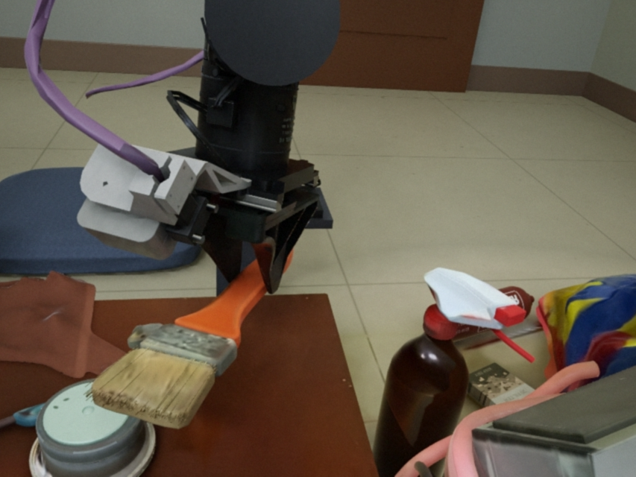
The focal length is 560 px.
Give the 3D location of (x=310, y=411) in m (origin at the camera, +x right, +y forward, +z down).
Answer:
(-0.006, 0.424, 0.130)

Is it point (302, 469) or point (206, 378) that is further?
point (302, 469)

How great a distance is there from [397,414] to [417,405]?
0.028 m

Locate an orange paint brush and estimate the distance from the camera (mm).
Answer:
[212,335], 351 mm

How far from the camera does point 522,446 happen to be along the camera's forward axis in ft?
0.903

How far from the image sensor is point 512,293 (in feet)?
2.799

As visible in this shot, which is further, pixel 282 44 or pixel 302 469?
pixel 302 469

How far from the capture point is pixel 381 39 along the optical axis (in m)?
2.041

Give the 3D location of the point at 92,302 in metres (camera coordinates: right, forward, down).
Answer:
(-0.204, 0.517, 0.058)

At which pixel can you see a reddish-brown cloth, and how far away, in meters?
(40, 329), 0.475 meters

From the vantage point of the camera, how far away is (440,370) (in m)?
0.529

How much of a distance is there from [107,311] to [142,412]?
9.34 inches

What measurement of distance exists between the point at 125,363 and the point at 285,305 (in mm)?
230

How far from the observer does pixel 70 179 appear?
1089 mm

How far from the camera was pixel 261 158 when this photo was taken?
32.5 cm

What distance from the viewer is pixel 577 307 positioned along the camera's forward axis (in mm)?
707

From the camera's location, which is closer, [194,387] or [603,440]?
[603,440]

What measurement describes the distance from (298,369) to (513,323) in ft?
0.602

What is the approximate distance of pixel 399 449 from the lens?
0.573 meters
